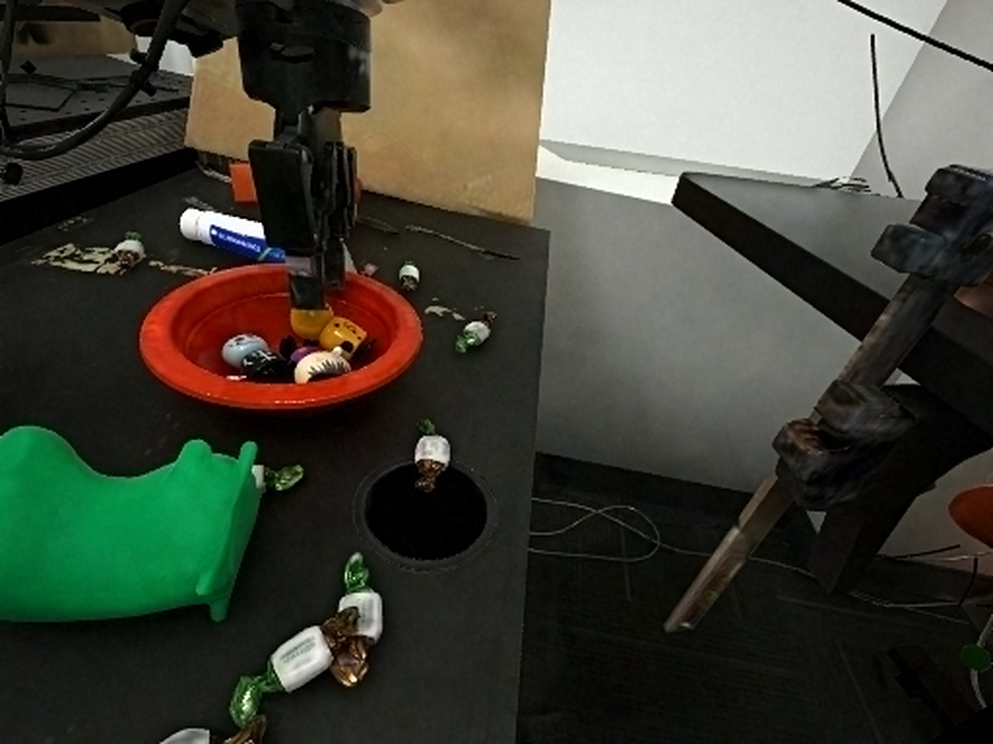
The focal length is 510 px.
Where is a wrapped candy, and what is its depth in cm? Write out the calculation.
Pixel: (315, 648)
Opposite edges: (282, 645), (308, 681)
Apparent size = √((308 - 282)² + (681 - 645)²) = 44 px
Physical size ≈ 1.9 cm
Depth = focal length · physical size / apparent size = 510 · 1.9 / 44 = 22.0 cm
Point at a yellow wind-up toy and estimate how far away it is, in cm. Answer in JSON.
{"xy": [348, 347], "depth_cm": 36.7}
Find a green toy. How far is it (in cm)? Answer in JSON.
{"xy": [99, 560], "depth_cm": 20.4}
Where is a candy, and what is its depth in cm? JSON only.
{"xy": [355, 576], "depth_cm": 25.0}
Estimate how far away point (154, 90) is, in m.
0.227
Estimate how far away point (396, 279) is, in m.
0.533
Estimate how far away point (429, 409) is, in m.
0.375
